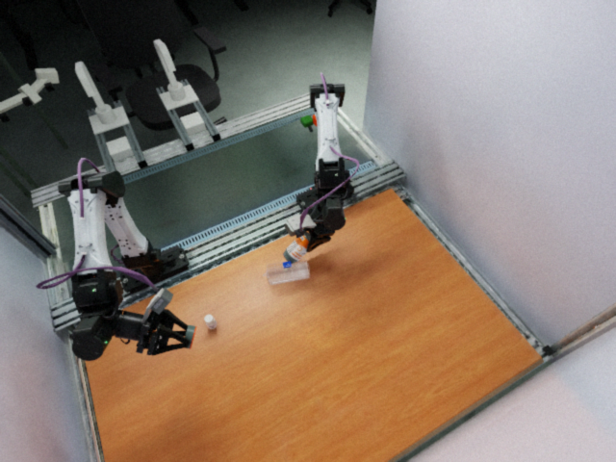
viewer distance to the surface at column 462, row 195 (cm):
119.2
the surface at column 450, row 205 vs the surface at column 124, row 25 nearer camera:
surface at column 450, row 205
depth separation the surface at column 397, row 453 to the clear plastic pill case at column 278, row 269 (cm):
20.3
